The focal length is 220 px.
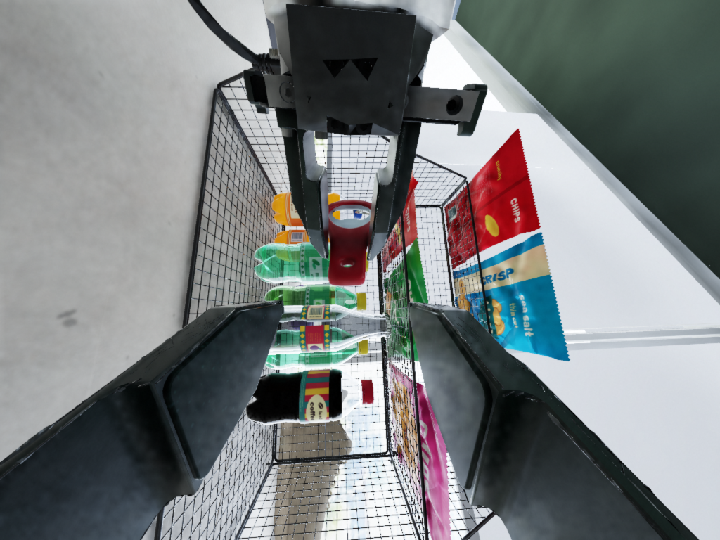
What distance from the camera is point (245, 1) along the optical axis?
0.31 metres

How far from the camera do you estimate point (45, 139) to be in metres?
0.10

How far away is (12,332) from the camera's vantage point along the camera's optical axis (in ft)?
0.28

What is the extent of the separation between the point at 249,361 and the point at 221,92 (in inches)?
11.70

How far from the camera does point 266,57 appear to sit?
0.13m

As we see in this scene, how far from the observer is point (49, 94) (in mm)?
97

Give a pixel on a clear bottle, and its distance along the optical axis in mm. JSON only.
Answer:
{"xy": [310, 320], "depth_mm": 227}

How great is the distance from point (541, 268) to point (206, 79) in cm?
42.1

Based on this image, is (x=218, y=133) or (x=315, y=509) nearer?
(x=218, y=133)

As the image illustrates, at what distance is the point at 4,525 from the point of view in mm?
23

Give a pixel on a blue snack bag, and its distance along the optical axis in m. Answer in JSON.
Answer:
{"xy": [508, 272], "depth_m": 0.312}

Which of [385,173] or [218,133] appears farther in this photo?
[218,133]

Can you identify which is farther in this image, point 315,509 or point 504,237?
point 315,509

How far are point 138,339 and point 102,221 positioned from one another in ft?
0.24

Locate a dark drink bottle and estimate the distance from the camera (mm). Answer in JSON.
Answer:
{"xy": [312, 386], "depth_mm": 283}

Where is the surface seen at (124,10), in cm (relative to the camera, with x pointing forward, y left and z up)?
(13.1, 14.2, 15.6)

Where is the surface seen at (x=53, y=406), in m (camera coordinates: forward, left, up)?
(0.097, 0.137, -0.061)

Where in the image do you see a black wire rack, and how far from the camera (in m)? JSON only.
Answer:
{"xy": [387, 401], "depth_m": 0.408}

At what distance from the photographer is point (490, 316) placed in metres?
0.34

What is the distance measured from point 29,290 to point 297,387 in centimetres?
24.8

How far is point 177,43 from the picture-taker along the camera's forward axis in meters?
0.17

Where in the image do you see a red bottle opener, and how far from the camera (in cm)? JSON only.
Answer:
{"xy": [345, 233], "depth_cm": 14.3}

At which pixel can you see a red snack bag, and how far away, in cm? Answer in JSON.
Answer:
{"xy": [492, 210], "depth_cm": 34.0}
